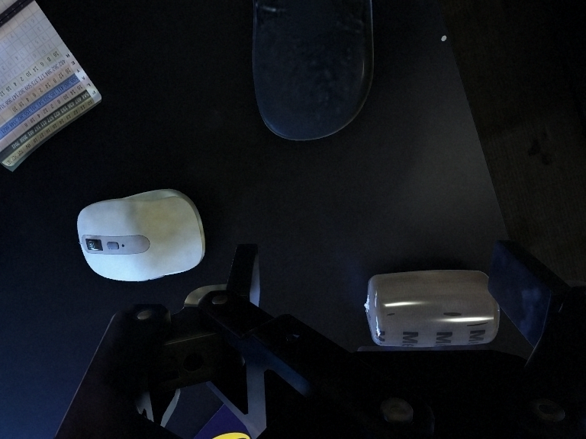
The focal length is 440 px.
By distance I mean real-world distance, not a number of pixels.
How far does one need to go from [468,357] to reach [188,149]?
0.258m

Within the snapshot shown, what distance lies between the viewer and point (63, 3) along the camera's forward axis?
0.974 feet

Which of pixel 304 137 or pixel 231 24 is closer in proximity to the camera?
pixel 304 137

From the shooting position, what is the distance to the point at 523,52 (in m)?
0.943

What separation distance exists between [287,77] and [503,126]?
0.878m

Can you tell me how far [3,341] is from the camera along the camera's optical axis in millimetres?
365

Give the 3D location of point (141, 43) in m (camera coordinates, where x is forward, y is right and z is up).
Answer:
(0.299, -0.103, 0.120)

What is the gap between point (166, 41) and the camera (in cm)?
29.8

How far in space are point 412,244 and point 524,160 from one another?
0.822 m

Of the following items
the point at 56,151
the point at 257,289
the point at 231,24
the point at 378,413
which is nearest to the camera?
the point at 378,413

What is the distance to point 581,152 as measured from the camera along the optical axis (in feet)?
3.223

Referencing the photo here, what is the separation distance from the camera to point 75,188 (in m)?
0.328

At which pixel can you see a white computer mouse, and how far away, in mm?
(166, 225), 299 mm

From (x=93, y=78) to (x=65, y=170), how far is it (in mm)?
71

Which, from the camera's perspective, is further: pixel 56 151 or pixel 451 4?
pixel 451 4

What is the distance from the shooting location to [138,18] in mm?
295

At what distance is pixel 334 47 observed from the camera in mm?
244

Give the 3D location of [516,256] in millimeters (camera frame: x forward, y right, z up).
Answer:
(145, 74, -12)
